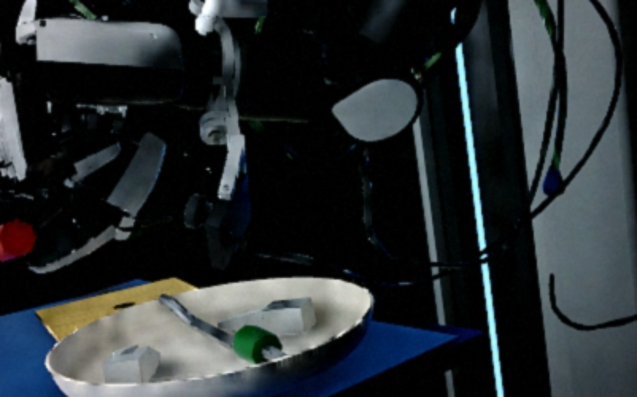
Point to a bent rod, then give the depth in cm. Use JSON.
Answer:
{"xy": [248, 339], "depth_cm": 47.6}

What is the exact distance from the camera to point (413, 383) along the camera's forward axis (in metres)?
0.482

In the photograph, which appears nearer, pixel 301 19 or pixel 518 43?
pixel 301 19

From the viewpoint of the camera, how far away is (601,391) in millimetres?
862

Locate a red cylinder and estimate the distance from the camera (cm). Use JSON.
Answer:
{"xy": [18, 235], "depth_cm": 48.8}

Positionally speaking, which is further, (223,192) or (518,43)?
(518,43)

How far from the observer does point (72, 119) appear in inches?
27.31

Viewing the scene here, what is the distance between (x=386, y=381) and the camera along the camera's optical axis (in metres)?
0.468

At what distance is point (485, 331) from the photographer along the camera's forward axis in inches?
36.54

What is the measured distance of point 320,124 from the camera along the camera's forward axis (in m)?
0.522

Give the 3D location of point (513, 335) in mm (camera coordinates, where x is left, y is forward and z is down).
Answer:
(-206, 903, 145)

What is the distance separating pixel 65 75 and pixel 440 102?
0.546 metres

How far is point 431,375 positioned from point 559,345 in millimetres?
411

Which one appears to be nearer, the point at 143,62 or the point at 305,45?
the point at 143,62

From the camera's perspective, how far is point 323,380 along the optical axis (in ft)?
1.565

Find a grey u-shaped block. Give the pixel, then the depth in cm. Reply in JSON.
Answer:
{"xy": [270, 319], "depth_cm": 55.3}

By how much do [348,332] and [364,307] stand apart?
7.0 cm

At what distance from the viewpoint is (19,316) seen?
0.744 metres

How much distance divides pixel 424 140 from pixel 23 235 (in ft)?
1.775

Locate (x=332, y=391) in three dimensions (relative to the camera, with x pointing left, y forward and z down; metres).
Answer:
(-0.008, 0.458, 0.103)
